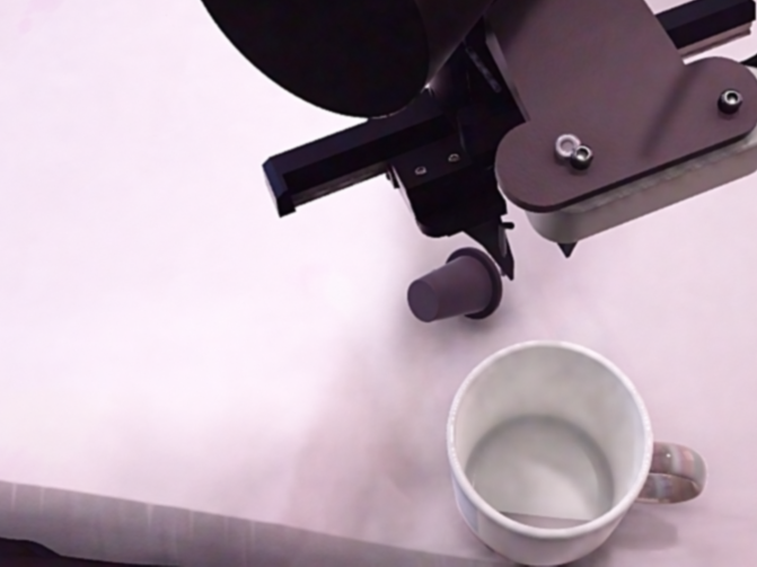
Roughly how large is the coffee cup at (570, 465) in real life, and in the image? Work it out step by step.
Physical span ≈ 8.6 cm
Edge pixels: (508, 347), (608, 536)
Apparent span = √((608 − 508)² + (536 − 347)²) = 214 px
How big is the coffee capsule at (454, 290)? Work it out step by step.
Physical span ≈ 4.2 cm
Edge pixels: (411, 313), (488, 274)
Apparent span = √((488 − 411)² + (313 − 274)²) = 86 px
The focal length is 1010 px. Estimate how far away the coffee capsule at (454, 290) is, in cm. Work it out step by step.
Depth = focal length × physical span / apparent span = 1010 × 4.2 / 86 = 49.3 cm
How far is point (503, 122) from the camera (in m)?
0.290
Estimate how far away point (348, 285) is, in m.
0.533
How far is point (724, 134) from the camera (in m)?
0.243
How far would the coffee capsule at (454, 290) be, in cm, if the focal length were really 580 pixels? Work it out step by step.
Depth = focal length × physical span / apparent span = 580 × 4.2 / 86 = 28.3 cm
